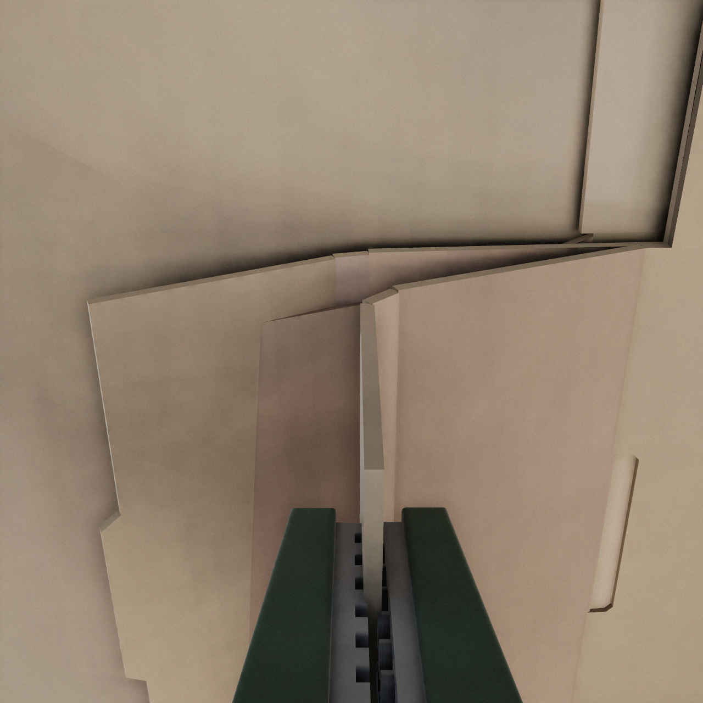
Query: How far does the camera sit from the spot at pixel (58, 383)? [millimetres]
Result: 128 mm
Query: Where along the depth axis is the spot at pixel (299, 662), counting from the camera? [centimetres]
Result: 6.3 cm
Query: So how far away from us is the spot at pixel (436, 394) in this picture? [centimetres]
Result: 10.6 cm
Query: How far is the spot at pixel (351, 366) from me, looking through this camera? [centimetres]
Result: 11.6 cm
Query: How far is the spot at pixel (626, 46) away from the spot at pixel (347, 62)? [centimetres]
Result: 3.5 cm
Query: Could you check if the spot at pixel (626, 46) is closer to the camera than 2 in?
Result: No
